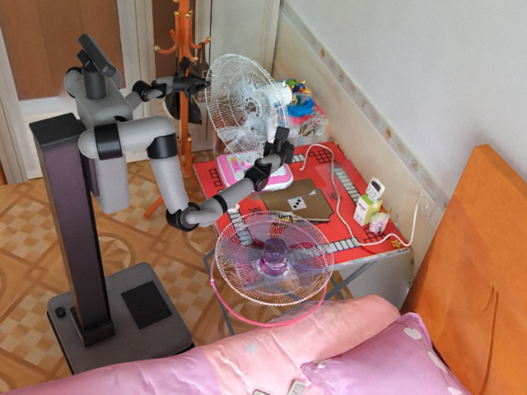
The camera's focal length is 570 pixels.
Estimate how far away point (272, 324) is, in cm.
200.6
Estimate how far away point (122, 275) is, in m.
2.529
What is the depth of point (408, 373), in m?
1.780
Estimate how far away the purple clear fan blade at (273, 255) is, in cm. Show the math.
True size ~ 31.7 cm
Endpoints: (223, 255), (310, 255)
Size in pixels = 310 - 223 = 87 px
Depth = focal length * true size / size in pixels = 570 * 31.7 / 87 = 207.7 cm
